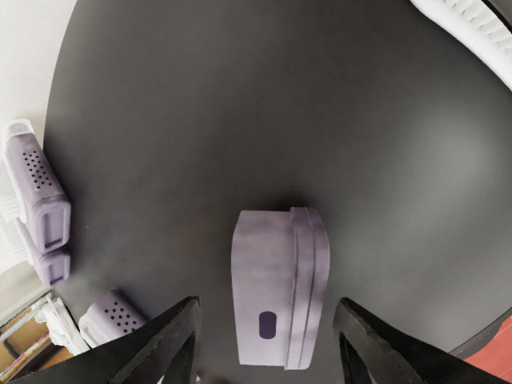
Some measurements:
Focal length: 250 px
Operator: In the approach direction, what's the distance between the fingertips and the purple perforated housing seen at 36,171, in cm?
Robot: 10.7 cm along the approach axis.
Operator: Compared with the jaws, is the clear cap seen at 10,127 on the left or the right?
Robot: Looks like left.
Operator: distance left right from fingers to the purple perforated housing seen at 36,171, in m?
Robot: It comes to 0.232 m left.
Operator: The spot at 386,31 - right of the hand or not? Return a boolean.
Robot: True
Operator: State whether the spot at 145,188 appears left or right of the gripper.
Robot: Easy: left.
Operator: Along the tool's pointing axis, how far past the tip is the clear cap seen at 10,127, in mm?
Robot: About 120 mm, forward only.
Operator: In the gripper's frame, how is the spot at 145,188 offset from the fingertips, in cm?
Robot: Move the gripper 7.9 cm left, 2.9 cm up and 7.3 cm forward.
